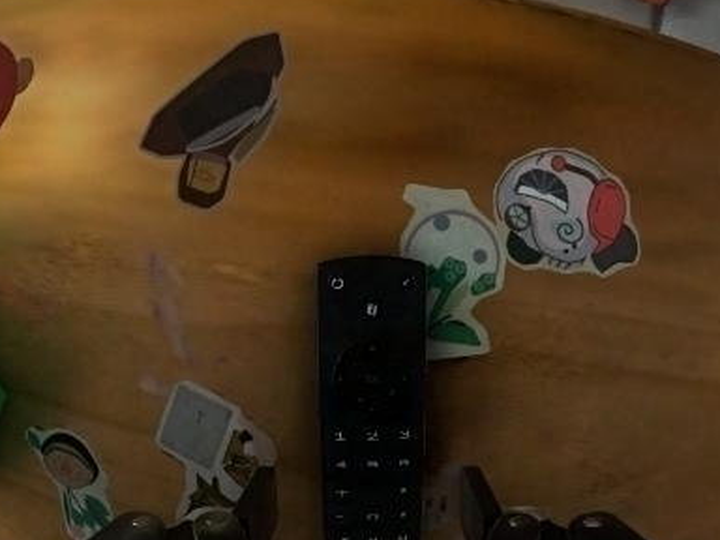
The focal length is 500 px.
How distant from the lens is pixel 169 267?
0.180m

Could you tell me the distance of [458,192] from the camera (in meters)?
0.175

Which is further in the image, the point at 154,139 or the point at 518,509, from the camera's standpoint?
the point at 154,139

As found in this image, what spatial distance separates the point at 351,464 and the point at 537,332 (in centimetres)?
8.3

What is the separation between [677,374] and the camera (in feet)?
0.579

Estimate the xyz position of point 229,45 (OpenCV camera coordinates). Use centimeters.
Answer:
(-5.1, -8.7, 17.4)

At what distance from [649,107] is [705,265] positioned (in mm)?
70

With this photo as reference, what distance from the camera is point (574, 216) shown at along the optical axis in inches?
6.87

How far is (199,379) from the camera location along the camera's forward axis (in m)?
0.182

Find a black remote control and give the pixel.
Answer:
(359,456)

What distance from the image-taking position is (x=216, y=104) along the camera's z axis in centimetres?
17.6

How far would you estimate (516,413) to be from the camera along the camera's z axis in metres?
0.179

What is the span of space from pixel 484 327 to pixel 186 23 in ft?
0.548

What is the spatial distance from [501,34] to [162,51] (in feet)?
0.442

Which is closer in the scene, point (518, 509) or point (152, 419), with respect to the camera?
point (518, 509)

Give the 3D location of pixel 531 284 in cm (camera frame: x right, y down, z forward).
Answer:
(6.4, 0.5, 17.6)

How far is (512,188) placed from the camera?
0.175 m

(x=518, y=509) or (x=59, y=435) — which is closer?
(x=518, y=509)
